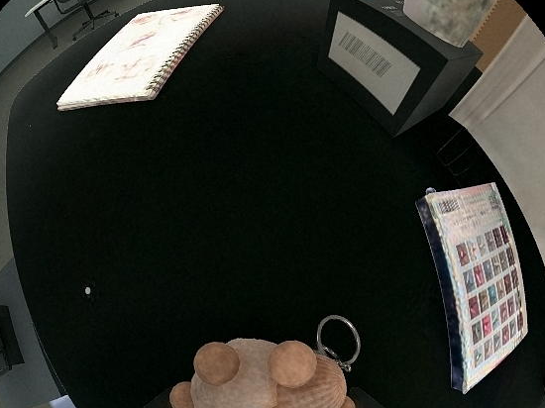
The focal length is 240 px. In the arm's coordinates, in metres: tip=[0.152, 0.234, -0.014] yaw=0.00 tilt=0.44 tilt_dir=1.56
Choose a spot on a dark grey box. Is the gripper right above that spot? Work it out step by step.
Dark grey box: at (357, 48)
Going straight down, the gripper lands at: (262, 385)
Offset right in the image ≈ 0.071 m
Offset up in the image ≈ 0.226 m
Image right, in the arm's axes = (cos(yaw), sin(yaw)) = (cos(0.00), sin(0.00)) = (1.000, 0.000)
Image up, in the arm's axes = (-sin(yaw), cos(yaw)) = (0.000, 1.000)
Move = offset right × image right + offset up × image up = 0.071 × (1.000, 0.000) + 0.226 × (0.000, 1.000) = (0.071, 0.226) m
New position = tip + move = (0.152, 0.234) + (0.071, 0.226) = (0.223, 0.460) m
Distance to move = √(0.071² + 0.226²) = 0.237 m
Lined up (within 0.02 m)? 0.237 ≥ 0.02, so no
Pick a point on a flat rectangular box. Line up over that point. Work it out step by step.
Flat rectangular box: at (468, 293)
Going straight down, the gripper lands at: (262, 385)
Offset right in the image ≈ 0.139 m
Offset up in the image ≈ 0.046 m
Image right, in the arm's axes = (cos(yaw), sin(yaw)) = (cos(0.00), sin(0.00)) = (1.000, 0.000)
Image up, in the arm's axes = (-sin(yaw), cos(yaw)) = (0.000, 1.000)
Move = offset right × image right + offset up × image up = 0.139 × (1.000, 0.000) + 0.046 × (0.000, 1.000) = (0.139, 0.046) m
New position = tip + move = (0.152, 0.234) + (0.139, 0.046) = (0.291, 0.280) m
Distance to move = √(0.139² + 0.046²) = 0.146 m
Lined up before the move (within 0.02 m)? 0.146 ≥ 0.02, so no
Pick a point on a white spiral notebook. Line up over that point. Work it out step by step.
White spiral notebook: at (144, 45)
Going straight down, the gripper lands at: (262, 385)
Offset right in the image ≈ -0.141 m
Offset up in the image ≈ 0.322 m
Image right, in the arm's axes = (cos(yaw), sin(yaw)) = (cos(0.00), sin(0.00)) = (1.000, 0.000)
Image up, in the arm's axes = (-sin(yaw), cos(yaw)) = (0.000, 1.000)
Move = offset right × image right + offset up × image up = -0.141 × (1.000, 0.000) + 0.322 × (0.000, 1.000) = (-0.141, 0.322) m
New position = tip + move = (0.152, 0.234) + (-0.141, 0.322) = (0.011, 0.556) m
Distance to move = √((-0.141)² + 0.322²) = 0.352 m
Lined up before the move (within 0.02 m)? 0.352 ≥ 0.02, so no
